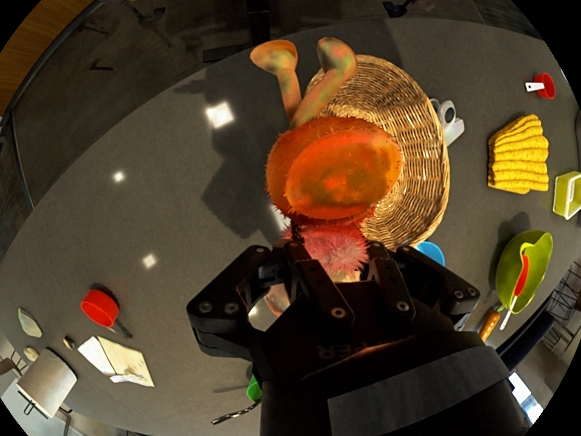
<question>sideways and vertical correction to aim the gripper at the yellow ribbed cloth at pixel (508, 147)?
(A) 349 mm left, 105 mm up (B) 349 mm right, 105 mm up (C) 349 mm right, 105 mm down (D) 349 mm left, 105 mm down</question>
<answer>B</answer>
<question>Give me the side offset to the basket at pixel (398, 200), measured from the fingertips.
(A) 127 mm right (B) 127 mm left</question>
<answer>A</answer>
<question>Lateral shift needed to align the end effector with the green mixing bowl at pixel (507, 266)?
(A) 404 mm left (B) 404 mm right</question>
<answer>B</answer>
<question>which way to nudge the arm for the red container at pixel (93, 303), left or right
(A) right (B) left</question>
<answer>B</answer>
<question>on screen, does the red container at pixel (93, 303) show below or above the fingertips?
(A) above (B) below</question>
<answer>B</answer>
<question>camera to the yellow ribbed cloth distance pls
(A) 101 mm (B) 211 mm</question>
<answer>B</answer>
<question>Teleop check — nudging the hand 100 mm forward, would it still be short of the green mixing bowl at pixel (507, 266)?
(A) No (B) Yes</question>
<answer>A</answer>
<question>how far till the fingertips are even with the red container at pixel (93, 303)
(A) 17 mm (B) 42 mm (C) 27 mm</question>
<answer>B</answer>
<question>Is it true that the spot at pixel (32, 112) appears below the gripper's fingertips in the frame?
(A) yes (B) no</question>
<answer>B</answer>
